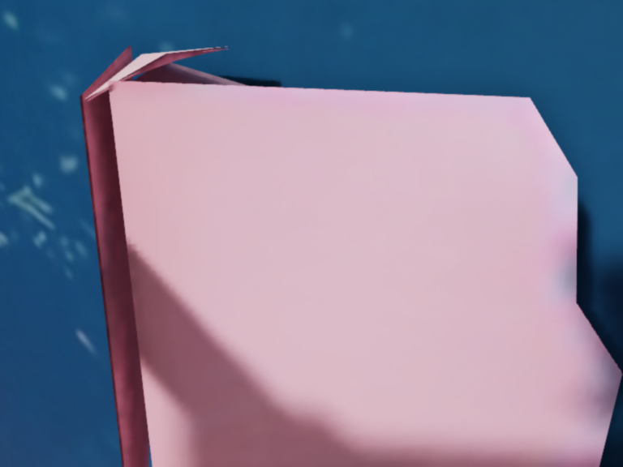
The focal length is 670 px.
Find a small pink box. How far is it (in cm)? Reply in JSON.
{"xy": [251, 224], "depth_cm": 9.9}
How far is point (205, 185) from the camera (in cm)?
9.8
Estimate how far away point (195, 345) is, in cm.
10.9
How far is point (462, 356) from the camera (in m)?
0.10
